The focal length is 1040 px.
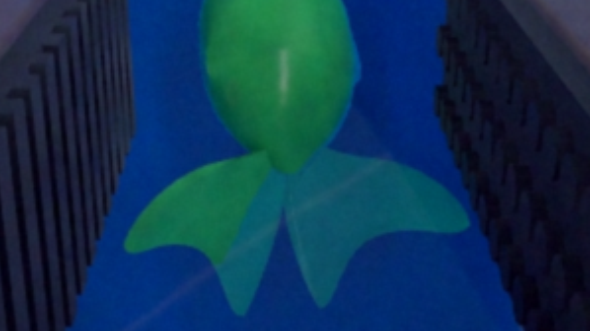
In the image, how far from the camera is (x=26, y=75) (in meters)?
0.061

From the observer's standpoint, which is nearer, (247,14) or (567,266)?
(567,266)

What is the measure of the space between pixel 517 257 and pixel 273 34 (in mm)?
39

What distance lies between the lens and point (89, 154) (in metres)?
0.079

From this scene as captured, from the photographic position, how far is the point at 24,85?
60mm

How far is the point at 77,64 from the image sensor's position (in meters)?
0.074

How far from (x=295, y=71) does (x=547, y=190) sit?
0.133 feet

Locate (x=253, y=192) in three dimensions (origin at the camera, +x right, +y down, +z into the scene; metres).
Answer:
(-0.004, 0.003, 0.104)

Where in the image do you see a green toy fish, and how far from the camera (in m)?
(281, 64), 0.100 m

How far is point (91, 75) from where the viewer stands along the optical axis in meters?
0.079

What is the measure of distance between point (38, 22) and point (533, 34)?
0.034 m

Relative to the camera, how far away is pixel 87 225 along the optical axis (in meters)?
0.077

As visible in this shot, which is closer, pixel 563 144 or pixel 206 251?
pixel 563 144

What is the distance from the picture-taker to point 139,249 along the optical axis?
95 mm

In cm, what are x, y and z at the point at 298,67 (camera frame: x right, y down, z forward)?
(0.0, -0.9, 10.0)

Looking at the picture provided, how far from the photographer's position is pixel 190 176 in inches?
3.81

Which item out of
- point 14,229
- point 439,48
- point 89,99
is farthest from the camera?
point 439,48
